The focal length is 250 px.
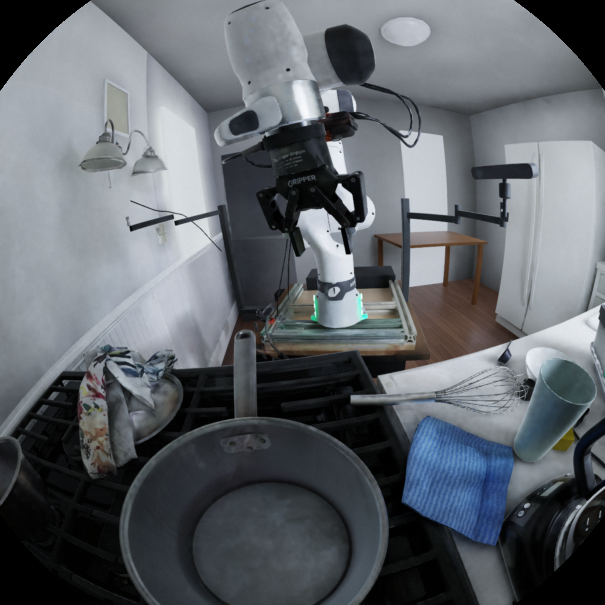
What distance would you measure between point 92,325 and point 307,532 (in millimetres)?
925

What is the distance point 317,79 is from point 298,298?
3.181 feet

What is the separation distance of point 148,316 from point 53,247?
2.038ft

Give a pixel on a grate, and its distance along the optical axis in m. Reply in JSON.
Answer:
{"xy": [361, 368], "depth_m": 0.413}

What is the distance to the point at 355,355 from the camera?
45.2 cm

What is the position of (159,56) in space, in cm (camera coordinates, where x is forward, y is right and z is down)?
(90.8, -94.1, -162.2)

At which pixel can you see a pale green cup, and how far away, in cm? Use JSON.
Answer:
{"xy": [544, 413], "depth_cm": 17.3}

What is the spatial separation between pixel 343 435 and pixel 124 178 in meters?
1.324

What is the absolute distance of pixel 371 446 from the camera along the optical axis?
0.266 m

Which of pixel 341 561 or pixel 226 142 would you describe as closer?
pixel 341 561

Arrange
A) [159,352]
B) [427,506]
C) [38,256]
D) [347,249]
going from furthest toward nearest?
[38,256] > [159,352] > [347,249] > [427,506]

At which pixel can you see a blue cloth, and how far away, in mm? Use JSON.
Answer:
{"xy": [462, 496], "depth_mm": 179}

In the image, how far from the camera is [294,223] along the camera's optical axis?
1.145 feet

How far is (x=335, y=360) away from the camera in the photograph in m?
0.448

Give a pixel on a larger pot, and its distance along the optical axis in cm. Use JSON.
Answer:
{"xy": [248, 482], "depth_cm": 22.7}

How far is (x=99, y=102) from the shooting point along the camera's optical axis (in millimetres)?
592

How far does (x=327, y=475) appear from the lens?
0.196 meters

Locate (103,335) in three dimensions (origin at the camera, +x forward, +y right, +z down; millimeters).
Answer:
(733, -733, 123)

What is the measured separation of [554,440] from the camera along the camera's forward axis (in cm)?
16.4

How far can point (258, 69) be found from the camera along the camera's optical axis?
0.180m

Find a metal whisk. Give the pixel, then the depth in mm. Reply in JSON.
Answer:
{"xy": [359, 398], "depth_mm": 327}

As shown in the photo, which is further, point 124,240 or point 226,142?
point 124,240

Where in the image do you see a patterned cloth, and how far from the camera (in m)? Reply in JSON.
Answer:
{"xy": [111, 402], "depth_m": 0.272}
